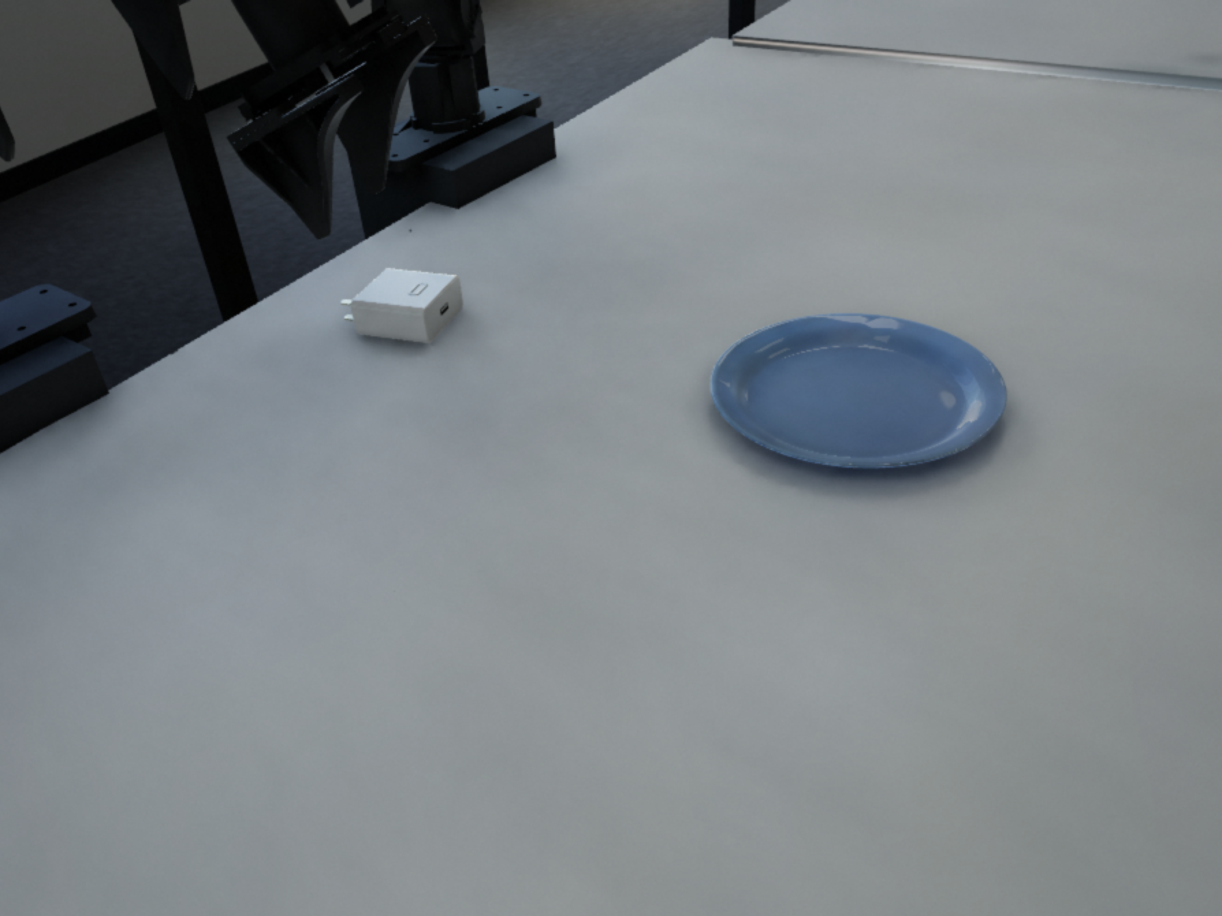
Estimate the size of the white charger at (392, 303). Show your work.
Actual size ≈ 8.3 cm
Edges: (347, 299), (460, 311)
Size in pixels = √((460 − 347)² + (311 − 299)²) = 114 px
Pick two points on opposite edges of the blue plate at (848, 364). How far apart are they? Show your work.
Actual size ≈ 17.4 cm
Edges: (710, 390), (1005, 390)
Size in pixels = 1005 − 710 = 295 px
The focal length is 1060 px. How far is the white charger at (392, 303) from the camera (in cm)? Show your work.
Depth = focal length × actual size / size in pixels = 1060 × 8.3 / 114 = 77.2 cm
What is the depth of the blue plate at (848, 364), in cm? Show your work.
Depth = focal length × actual size / size in pixels = 1060 × 17.4 / 295 = 62.5 cm
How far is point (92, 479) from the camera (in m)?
0.667
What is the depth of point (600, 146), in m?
1.046
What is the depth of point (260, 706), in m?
0.506
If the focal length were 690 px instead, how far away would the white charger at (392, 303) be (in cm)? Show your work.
Depth = focal length × actual size / size in pixels = 690 × 8.3 / 114 = 50.2 cm
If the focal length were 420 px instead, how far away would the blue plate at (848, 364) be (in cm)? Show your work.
Depth = focal length × actual size / size in pixels = 420 × 17.4 / 295 = 24.8 cm
